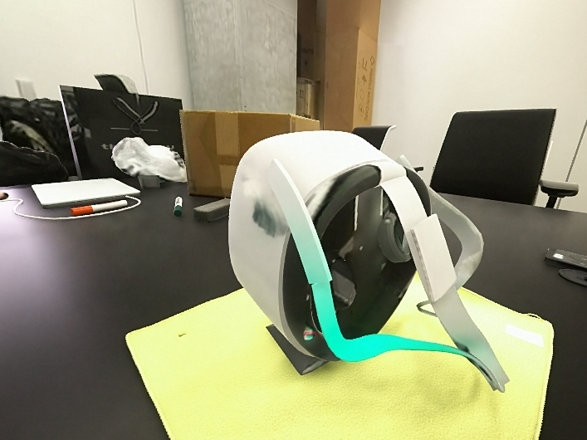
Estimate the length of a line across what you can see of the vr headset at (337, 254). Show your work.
True span ≈ 22.6 cm
Edge pixels: (229, 246), (477, 266)
Apparent span = √((477 - 229)² + (266 - 246)²) = 249 px
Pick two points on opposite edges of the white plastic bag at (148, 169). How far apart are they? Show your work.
True span ≈ 16.6 cm
Edge pixels: (142, 188), (157, 145)
Apparent span = √((157 - 142)² + (188 - 145)²) = 46 px
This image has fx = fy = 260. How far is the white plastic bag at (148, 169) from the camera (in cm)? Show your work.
Depth = focal length × true span / apparent span = 260 × 16.6 / 46 = 93.8 cm
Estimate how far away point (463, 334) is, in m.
0.210
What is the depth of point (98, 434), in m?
0.190
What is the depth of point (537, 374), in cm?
24.9
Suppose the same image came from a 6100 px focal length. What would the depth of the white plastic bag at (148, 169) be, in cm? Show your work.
Depth = focal length × true span / apparent span = 6100 × 16.6 / 46 = 2201.3 cm
